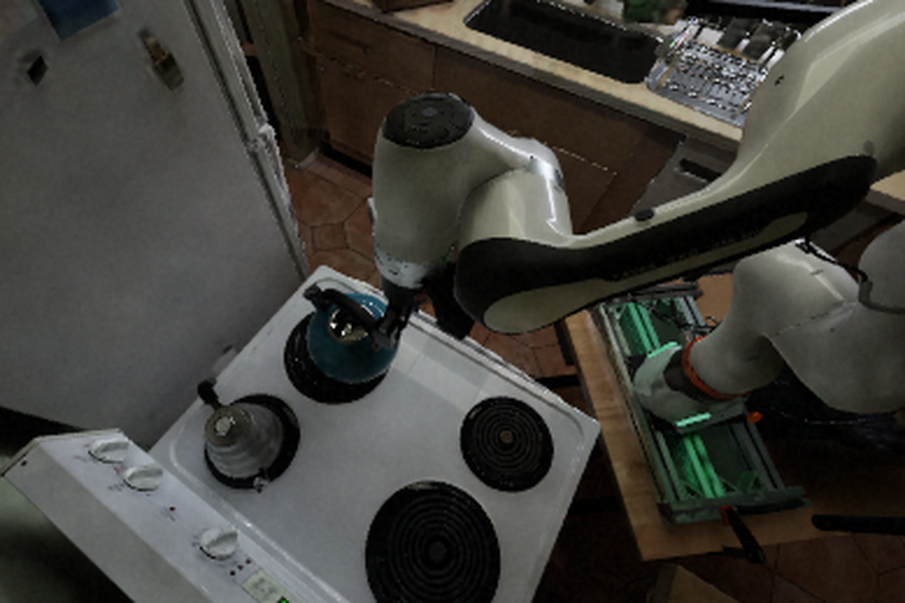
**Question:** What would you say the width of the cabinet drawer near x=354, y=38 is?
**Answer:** 8.6 inches, roughly.

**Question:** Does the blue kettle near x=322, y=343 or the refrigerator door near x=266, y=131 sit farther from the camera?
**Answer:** The refrigerator door is further away.

